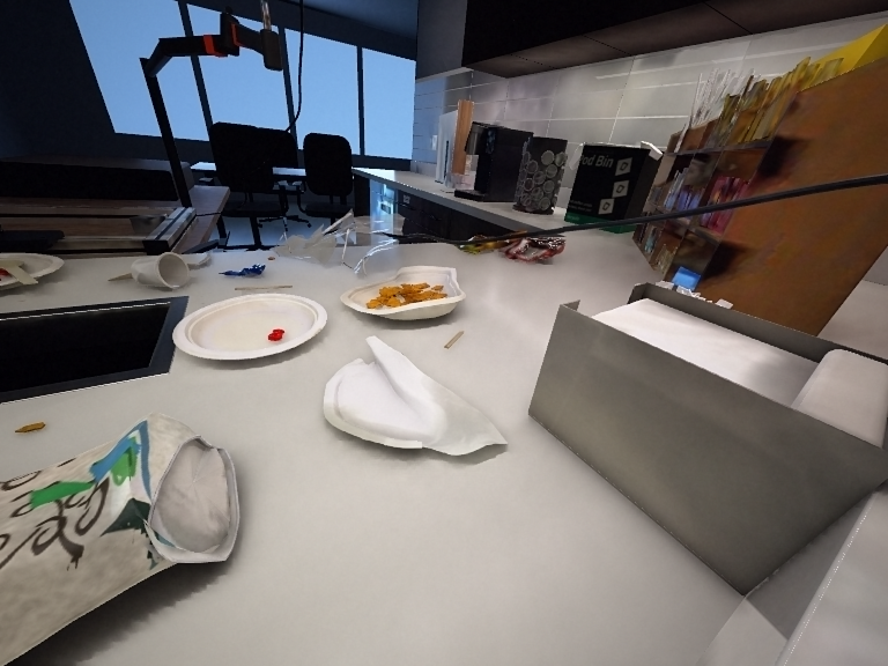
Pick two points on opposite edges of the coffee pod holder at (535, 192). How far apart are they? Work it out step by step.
Actual size ≈ 18.8 cm
Edges: (519, 171), (561, 179)
Size in pixels = sqrt((561 - 519)^2 + (179 - 171)^2) = 43 px
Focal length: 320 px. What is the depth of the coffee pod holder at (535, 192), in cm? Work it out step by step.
Distance from the camera = focal length * actual size / size in pixels = 320 * 18.8 / 43 = 139.9 cm
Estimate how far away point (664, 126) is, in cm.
127.1
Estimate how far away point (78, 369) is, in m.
0.55
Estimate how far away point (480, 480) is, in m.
0.23
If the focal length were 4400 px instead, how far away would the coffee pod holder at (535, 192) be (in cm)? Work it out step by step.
Distance from the camera = focal length * actual size / size in pixels = 4400 * 18.8 / 43 = 1923.7 cm
